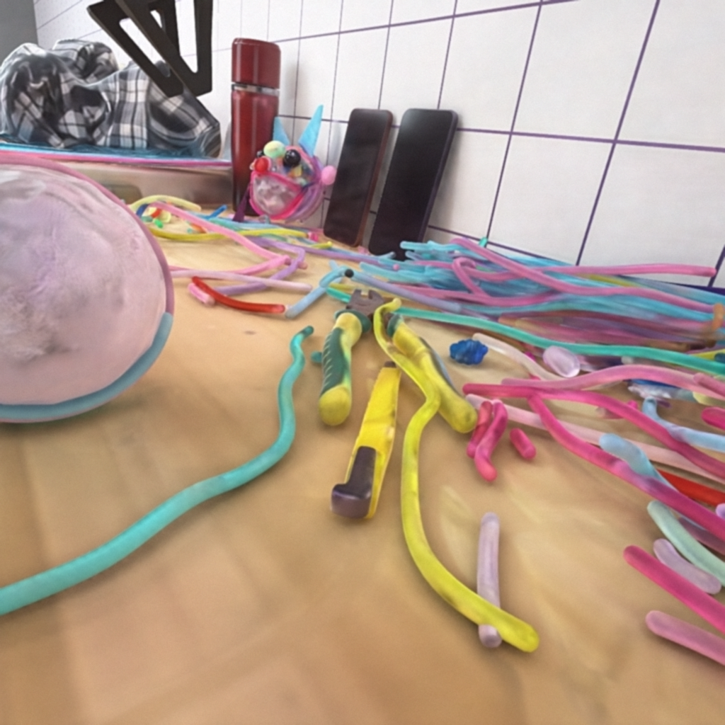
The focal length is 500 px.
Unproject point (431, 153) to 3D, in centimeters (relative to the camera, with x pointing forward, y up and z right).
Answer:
(51.8, 21.8, 7.2)

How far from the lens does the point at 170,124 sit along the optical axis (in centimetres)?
78.4

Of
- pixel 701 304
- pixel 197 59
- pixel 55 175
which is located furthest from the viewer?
pixel 197 59

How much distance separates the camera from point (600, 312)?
31.9 centimetres

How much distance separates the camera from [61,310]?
0.570 feet

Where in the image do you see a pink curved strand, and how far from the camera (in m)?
(262, 252), 0.498 m

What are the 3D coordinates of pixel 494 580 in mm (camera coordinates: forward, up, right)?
(151, -67, 40)

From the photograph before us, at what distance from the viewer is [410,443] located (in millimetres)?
205

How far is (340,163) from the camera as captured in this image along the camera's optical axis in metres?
0.64

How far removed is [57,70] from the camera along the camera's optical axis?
713 mm

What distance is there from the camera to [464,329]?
1.232 feet

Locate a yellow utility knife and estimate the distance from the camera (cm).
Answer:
(355,505), 16.9 cm

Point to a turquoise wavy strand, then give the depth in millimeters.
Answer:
(175, 508), 157 millimeters

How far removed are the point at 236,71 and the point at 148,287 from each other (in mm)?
609

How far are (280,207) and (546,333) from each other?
0.44 metres

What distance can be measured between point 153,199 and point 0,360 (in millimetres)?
397

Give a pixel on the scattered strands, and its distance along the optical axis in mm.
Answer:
(716, 522), 176 mm

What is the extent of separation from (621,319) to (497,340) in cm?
7.7

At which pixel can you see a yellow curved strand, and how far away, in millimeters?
(418, 549), 159 millimeters

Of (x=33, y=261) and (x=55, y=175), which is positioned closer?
(x=33, y=261)

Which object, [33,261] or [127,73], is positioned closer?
[33,261]

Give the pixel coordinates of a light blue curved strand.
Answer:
(648, 410)

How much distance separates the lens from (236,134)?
0.71 m
